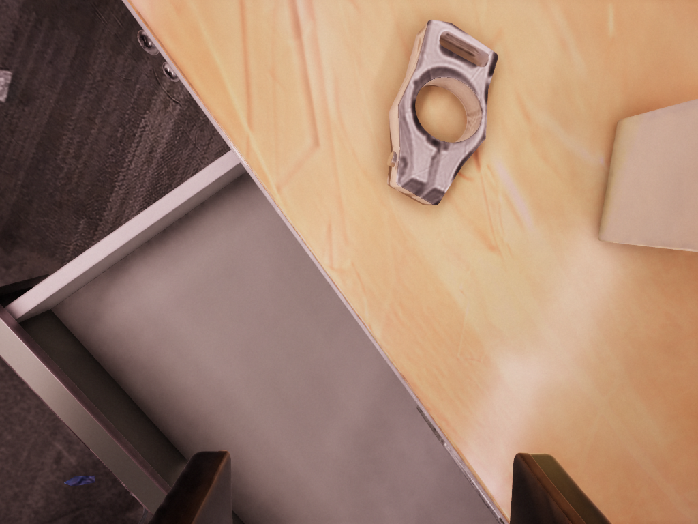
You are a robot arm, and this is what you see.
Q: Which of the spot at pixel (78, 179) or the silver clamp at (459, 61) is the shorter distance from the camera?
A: The silver clamp at (459, 61) is nearer.
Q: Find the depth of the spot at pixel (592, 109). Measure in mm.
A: 159 mm.
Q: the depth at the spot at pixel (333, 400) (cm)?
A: Depth: 37.4 cm.
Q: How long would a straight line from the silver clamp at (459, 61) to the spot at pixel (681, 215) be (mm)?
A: It's about 83 mm.
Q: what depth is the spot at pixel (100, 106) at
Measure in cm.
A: Close to 92.2 cm.
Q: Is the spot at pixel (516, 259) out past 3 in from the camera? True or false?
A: True.
